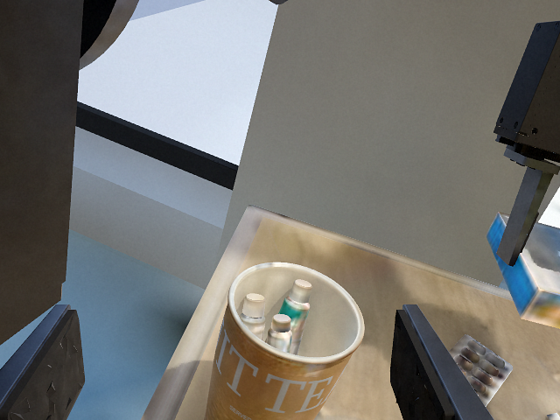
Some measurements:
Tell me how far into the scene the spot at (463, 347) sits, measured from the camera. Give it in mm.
~557 mm

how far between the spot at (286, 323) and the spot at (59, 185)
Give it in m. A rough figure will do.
~0.20 m

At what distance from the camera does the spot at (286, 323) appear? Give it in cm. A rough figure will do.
~37 cm

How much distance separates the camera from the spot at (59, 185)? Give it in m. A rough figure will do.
~0.21 m

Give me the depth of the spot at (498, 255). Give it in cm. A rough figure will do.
~45 cm

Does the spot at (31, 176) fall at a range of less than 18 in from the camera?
yep

